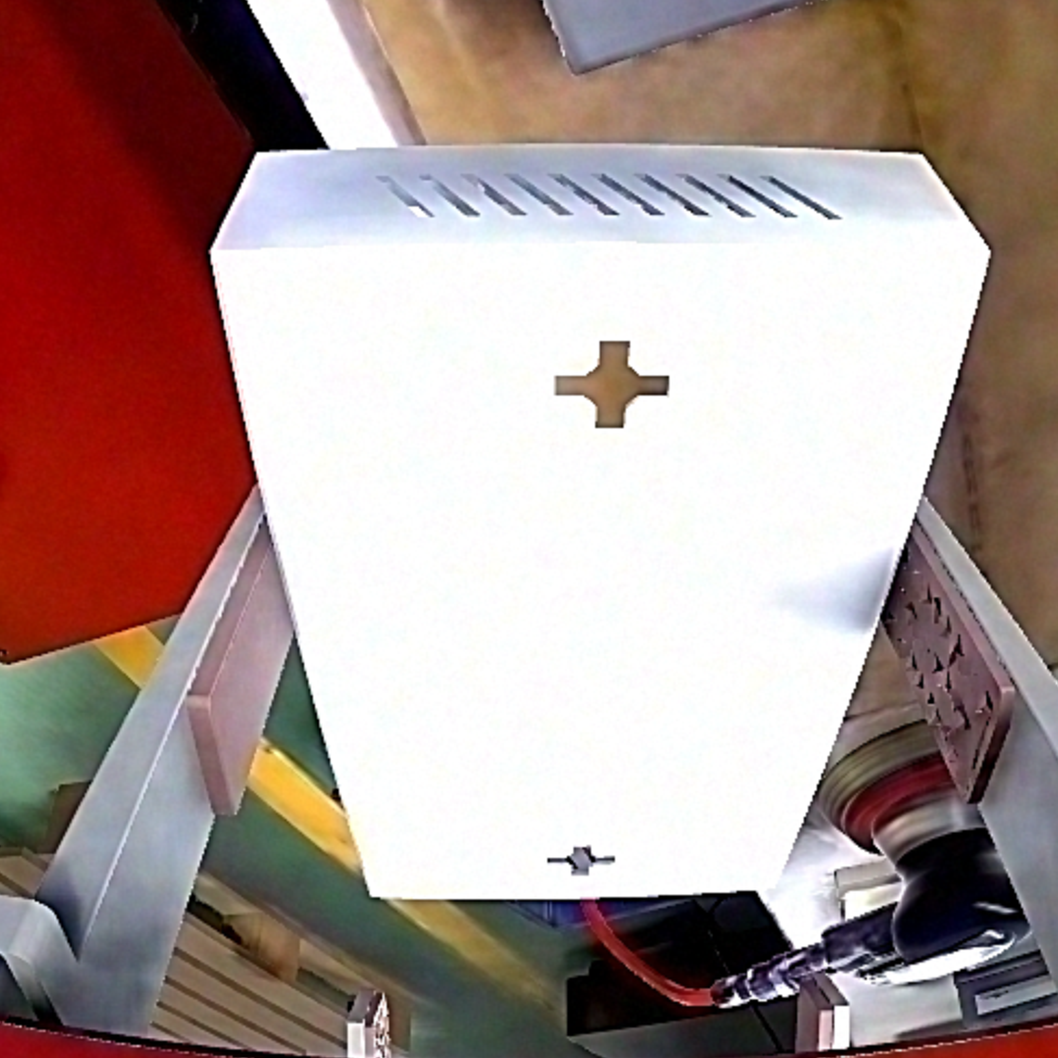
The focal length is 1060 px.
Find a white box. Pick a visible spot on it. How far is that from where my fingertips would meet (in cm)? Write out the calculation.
Where the fingertips would meet: pixel (589, 539), depth ≈ 16.8 cm
White box: pixel (502, 561), depth ≈ 14.9 cm
Forward = object depth − fingertip depth = 14.9 − 16.8 = -1.9 cm
Right of the fingertips ≈ -1.3 cm
Down from the fingertips ≈ 0.1 cm
Straight-line distance = √(forward² + right² + down²) = √((-1.9)² + (-1.3)² + 0.1²) = 2.3 cm
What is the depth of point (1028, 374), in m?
0.319
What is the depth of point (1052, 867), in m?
0.102
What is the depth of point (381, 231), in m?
0.120
